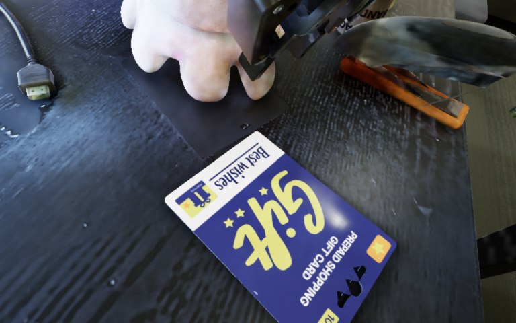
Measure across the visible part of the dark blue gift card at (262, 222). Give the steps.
Physical size ≈ 13.3 cm
Opposite edges: (199, 171), (362, 302)
Apparent size = √((362 − 199)² + (302 − 171)²) = 209 px
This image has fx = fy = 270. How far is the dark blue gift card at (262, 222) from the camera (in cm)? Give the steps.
Depth = focal length × physical size ÷ apparent size = 270 × 13.3 ÷ 209 = 17.2 cm
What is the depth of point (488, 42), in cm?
20.2
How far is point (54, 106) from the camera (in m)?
0.218
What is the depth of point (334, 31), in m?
0.330
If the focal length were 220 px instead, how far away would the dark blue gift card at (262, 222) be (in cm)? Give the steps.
Depth = focal length × physical size ÷ apparent size = 220 × 13.3 ÷ 209 = 14.0 cm
